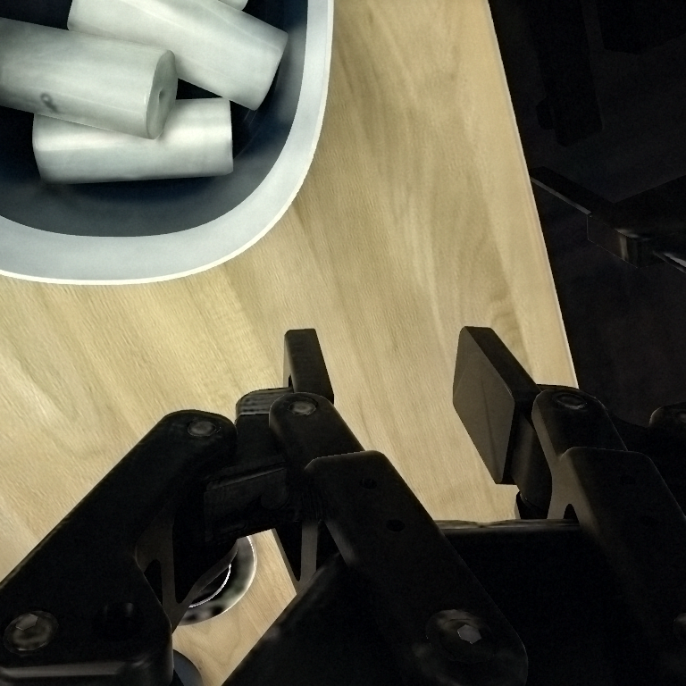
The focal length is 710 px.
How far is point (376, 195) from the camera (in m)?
0.33
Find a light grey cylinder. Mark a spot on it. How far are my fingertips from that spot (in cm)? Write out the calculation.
Where the fingertips would meet: pixel (380, 359), depth ≈ 17.4 cm
Light grey cylinder: pixel (12, 55), depth ≈ 25.7 cm
Forward = object depth − fingertip depth = 25.7 − 17.4 = 8.3 cm
Right of the fingertips ≈ -11.8 cm
Down from the fingertips ≈ -10.9 cm
Distance = √(forward² + right² + down²) = √(8.3² + (-11.8)² + (-10.9)²) = 18.1 cm
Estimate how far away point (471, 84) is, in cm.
31.3
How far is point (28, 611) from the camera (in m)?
0.08
